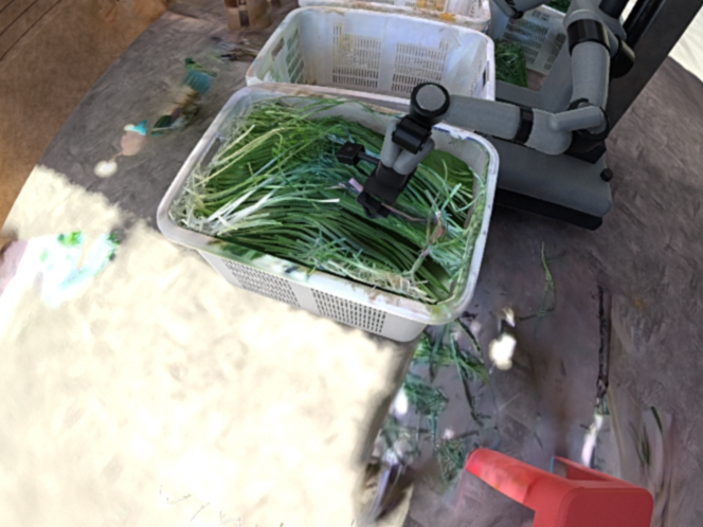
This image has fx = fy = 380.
What's the distance between the white plastic crate at (404, 323) and the white plastic basket at (311, 66)?
a: 23.6cm b: 11.2cm c: 49.9cm d: 105.3cm

d: 105.3cm

How much further from the camera does the white plastic basket at (311, 66) appear to be than the white plastic crate at (404, 323)?
a: 49.6cm b: 70.6cm c: 24.5cm d: 34.9cm

a: 49.6cm

the depth at pixel (390, 52)?
a: 84.3cm b: 122.4cm

b: 122.4cm

Is it more than 50cm from the camera to pixel (320, 159)?
a: No b: Yes

b: Yes

Does pixel (485, 156) appear closer to the camera than pixel (569, 203) in this picture?
a: Yes b: No

a: Yes

Which is farther from the spot the photo was taken from, pixel (345, 285) or pixel (579, 196)?
a: pixel (579, 196) b: pixel (345, 285)

a: pixel (579, 196)

Compute the depth of pixel (539, 512) in camera coordinates.
a: 28.5cm b: 16.0cm c: 51.1cm

c: 51.1cm

